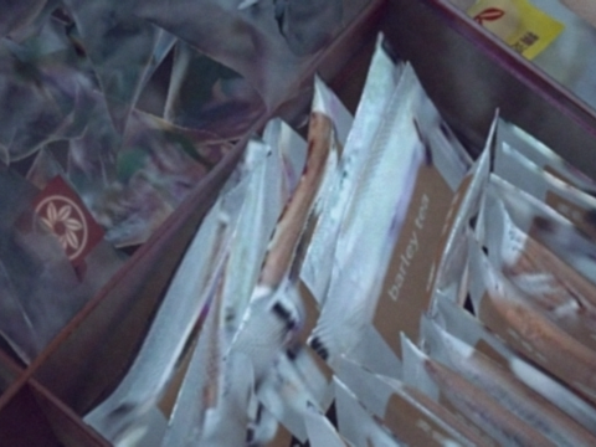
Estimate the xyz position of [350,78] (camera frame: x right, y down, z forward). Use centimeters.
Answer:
(1.3, -3.5, 51.6)

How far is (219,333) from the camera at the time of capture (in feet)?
1.55

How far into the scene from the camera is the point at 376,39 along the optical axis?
51.2 cm

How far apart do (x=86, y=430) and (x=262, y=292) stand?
4.9cm

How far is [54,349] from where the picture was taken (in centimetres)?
46.8

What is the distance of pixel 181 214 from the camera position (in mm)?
478

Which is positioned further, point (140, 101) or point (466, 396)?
point (140, 101)

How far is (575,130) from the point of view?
0.48 meters

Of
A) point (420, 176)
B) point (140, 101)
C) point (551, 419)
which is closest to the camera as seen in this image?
point (551, 419)

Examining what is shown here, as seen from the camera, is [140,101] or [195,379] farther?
[140,101]

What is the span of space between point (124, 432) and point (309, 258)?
59 mm

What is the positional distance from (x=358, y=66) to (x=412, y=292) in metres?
0.06

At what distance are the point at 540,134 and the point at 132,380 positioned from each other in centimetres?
11.5

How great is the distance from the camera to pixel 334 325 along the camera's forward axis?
0.47 metres

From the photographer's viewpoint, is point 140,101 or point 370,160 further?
point 140,101

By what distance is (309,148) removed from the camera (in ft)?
1.58

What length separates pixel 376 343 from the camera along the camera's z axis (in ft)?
1.61

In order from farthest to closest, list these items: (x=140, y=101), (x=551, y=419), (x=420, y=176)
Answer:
1. (x=140, y=101)
2. (x=420, y=176)
3. (x=551, y=419)

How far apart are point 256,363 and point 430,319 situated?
0.04 meters

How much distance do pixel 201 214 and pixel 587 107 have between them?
9.2cm

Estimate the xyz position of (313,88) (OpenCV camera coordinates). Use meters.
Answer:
(0.004, -0.032, 0.497)

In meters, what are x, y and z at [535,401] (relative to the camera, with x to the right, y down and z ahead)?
(0.052, 0.039, 0.458)

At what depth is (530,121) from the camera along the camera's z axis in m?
0.50
